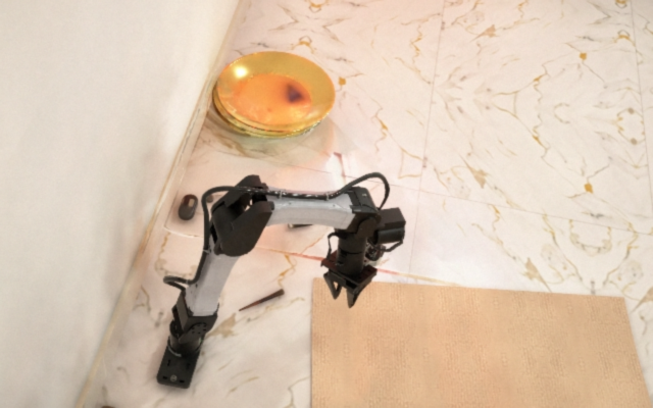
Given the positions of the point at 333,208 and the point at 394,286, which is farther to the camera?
the point at 394,286

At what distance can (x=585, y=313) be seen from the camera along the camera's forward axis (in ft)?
6.629

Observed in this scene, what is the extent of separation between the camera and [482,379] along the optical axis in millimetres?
1879

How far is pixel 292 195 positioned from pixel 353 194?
14.0 cm

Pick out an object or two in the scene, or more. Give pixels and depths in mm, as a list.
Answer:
- golden-yellow plate [250,96]: 2341 mm

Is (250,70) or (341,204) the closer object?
(341,204)

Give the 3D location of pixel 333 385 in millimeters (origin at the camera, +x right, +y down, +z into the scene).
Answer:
(14, 377, 1835)

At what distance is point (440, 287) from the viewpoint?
6.658ft

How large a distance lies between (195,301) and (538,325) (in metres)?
0.788

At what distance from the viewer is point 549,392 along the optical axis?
1875 mm

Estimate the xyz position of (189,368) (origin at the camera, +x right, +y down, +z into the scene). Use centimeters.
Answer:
(-28.1, 33.7, 180.4)

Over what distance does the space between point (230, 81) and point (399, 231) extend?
2.697 feet

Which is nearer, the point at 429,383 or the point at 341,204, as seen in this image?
the point at 341,204

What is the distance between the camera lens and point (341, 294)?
6.524ft

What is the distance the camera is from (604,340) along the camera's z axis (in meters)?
1.978

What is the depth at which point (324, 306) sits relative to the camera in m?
1.962

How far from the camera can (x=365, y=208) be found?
164.7cm

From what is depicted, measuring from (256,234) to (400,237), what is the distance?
327 millimetres
